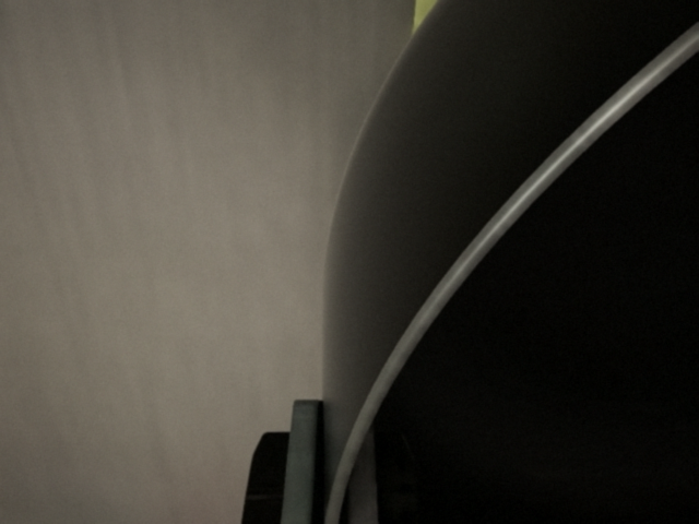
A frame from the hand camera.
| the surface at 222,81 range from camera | 7.2 in. |
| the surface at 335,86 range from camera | 7.3 in. |
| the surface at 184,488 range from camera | 11.4 in. |
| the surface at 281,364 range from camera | 9.8 in. |
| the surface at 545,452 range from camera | 9.4 in. |
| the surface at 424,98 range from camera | 4.0 in. |
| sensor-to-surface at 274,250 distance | 8.6 in. |
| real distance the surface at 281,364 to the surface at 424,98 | 6.5 in. |
